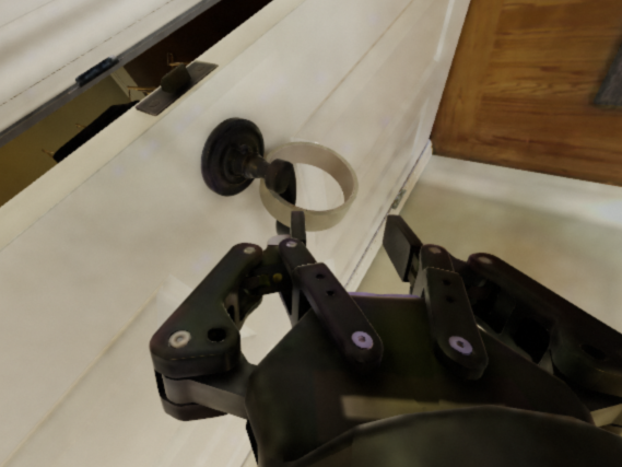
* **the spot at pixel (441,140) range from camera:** 116.4 cm
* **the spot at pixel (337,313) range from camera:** 8.3 cm
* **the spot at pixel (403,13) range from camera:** 41.2 cm
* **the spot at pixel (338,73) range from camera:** 30.0 cm
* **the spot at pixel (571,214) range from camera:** 96.6 cm
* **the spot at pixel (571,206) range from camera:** 98.1 cm
